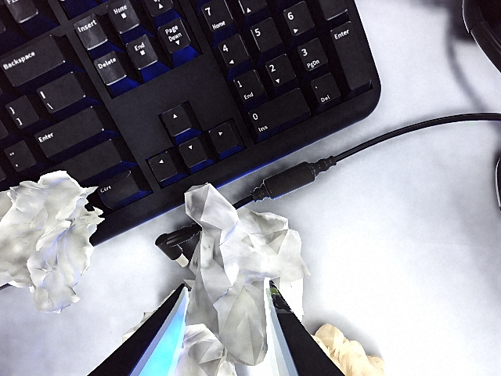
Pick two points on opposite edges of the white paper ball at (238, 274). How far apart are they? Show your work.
True size ≈ 6.3 cm
Opposite edges: (193, 273), (307, 276)
Apparent size = √((307 - 193)² + (276 - 273)²) = 114 px
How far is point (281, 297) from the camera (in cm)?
8.3
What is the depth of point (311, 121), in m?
0.12
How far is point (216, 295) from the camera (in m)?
0.08
